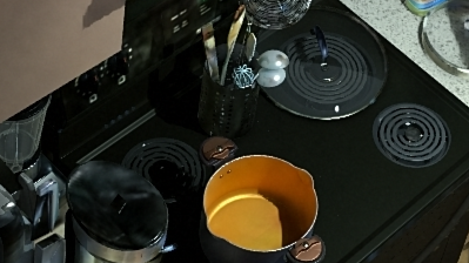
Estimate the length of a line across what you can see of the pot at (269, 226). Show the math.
Physical size ≈ 23.4 cm
Edge pixels: (202, 210), (317, 208)
Apparent size = √((317 − 202)² + (210 − 208)²) = 115 px
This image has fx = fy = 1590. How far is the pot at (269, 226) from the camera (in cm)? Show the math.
Distance = focal length × physical size ÷ apparent size = 1590 × 23.4 ÷ 115 = 323.5 cm
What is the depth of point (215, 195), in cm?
319.1
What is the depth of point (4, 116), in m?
2.626
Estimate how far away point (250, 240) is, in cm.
317.6
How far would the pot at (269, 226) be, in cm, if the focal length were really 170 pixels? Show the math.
Distance = focal length × physical size ÷ apparent size = 170 × 23.4 ÷ 115 = 34.6 cm
